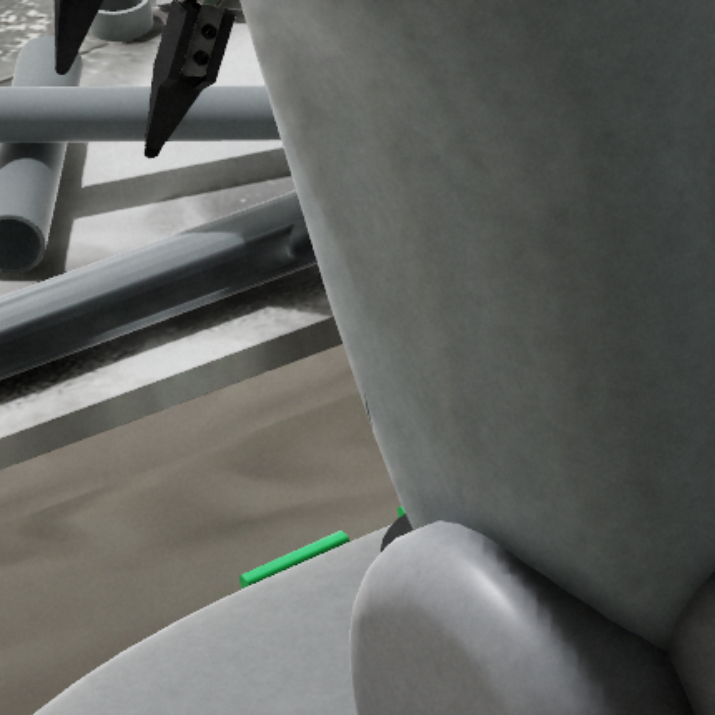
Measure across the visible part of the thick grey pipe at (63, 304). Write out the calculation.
True size ≈ 2.8 cm
Edge pixels: (54, 277), (80, 350)
Size in pixels = sqrt((80 - 54)^2 + (350 - 277)^2) = 77 px
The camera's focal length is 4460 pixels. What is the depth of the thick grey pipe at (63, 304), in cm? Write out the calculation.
Distance from the camera = focal length * true size / size in pixels = 4460 * 2.8 / 77 = 162.2 cm
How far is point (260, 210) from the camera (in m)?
1.66
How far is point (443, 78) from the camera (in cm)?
113.4
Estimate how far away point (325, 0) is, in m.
1.15
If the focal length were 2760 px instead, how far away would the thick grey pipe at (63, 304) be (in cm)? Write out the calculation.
Distance from the camera = focal length * true size / size in pixels = 2760 * 2.8 / 77 = 100.4 cm
